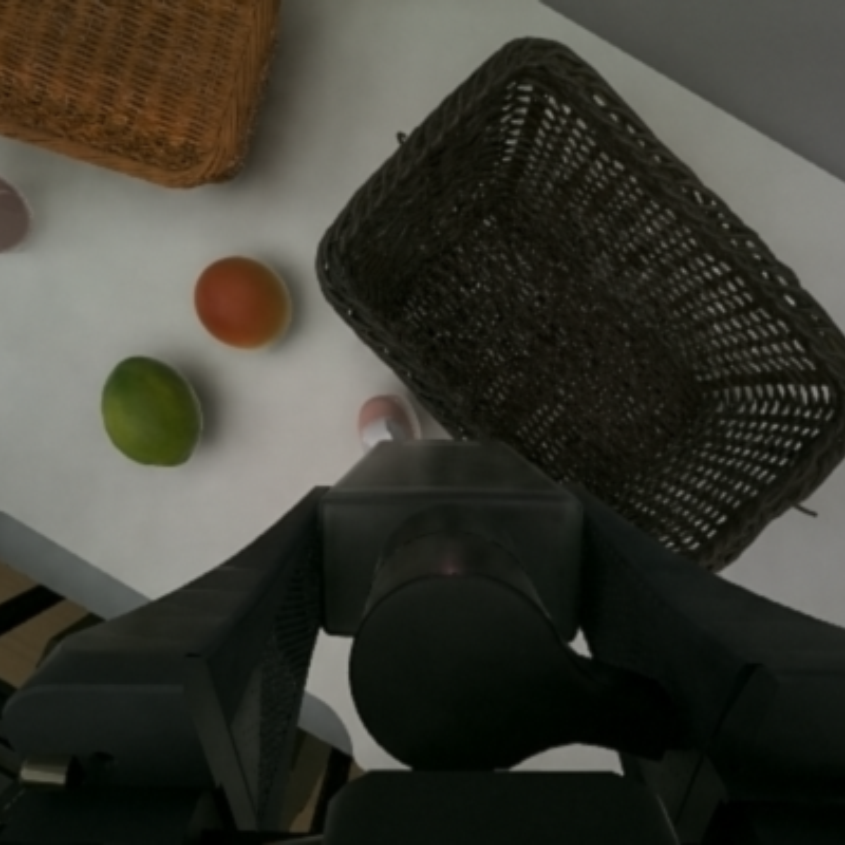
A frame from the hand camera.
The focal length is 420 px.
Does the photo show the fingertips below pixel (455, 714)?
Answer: No
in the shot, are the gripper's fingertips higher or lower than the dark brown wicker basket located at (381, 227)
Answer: Lower
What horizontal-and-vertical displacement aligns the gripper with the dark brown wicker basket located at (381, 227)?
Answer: Left by 4 cm and up by 8 cm
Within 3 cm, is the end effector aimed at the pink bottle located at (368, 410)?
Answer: No
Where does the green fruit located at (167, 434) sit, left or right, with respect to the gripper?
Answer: Left
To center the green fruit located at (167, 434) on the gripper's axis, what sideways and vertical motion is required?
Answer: Left by 19 cm and down by 5 cm
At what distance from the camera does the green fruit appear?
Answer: 30 cm
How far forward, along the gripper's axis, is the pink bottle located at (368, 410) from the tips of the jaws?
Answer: 13 cm
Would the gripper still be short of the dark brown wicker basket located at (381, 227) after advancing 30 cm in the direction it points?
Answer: No
